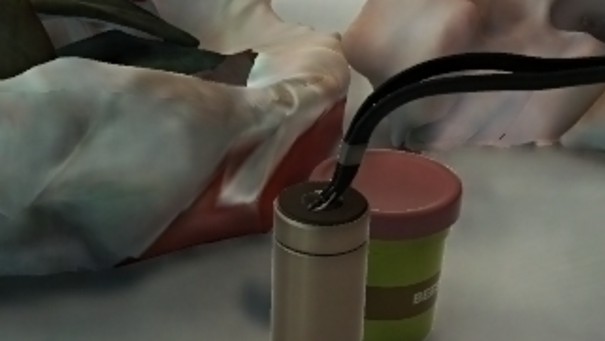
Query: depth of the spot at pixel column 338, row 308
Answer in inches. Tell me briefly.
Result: Looks like 14.4 inches.
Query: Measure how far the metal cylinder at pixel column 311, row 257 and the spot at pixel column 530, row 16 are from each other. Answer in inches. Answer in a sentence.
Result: I get 11.4 inches.
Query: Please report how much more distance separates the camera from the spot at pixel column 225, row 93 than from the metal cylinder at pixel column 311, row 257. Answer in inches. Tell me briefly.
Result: 4.3 inches farther.
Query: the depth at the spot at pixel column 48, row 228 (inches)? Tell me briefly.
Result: Close to 18.8 inches.
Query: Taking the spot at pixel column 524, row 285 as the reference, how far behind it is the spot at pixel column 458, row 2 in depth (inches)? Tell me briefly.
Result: 3.6 inches.
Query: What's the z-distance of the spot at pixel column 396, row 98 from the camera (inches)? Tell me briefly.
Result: Somewhere near 13.6 inches.
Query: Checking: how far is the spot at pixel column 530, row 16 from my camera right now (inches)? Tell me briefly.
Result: 24.2 inches or so.
